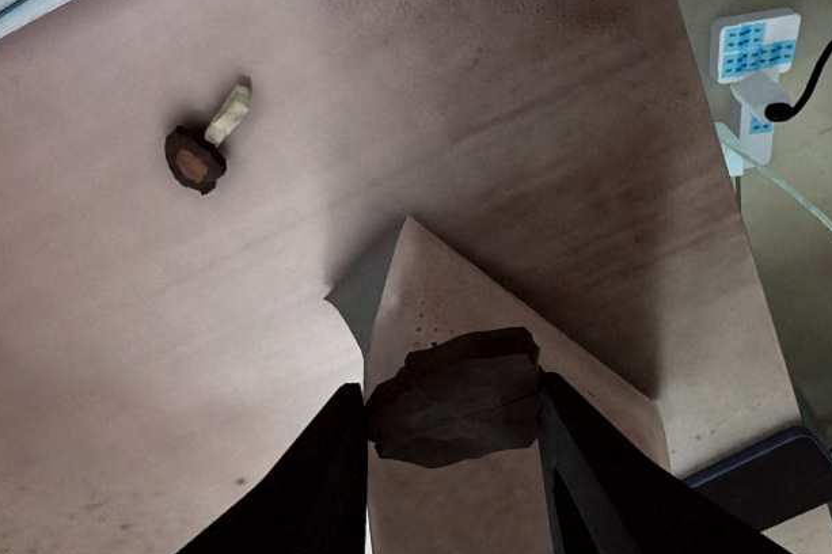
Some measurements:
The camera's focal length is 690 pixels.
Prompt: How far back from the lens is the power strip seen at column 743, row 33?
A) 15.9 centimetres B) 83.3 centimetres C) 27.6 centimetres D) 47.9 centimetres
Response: B)

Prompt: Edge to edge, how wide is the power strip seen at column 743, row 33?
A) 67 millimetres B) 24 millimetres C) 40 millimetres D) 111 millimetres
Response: A)

